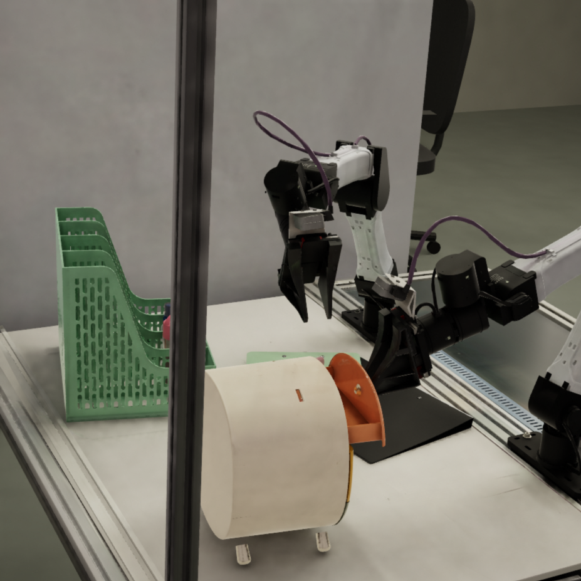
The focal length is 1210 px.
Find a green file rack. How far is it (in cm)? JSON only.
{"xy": [86, 353], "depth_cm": 211.6}
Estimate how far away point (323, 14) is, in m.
2.546
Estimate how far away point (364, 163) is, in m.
2.161
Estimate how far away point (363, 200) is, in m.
2.220
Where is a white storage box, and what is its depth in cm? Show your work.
Position in the image: (267, 467)
Opposite edges: (279, 360), (300, 529)
Size in the image = sqrt((300 - 279)^2 + (529 - 360)^2) = 170 px
True size ≈ 23.9 cm
Distance = focal length * true size / size in the image = 1210 * 23.9 / 170 = 170.1 cm
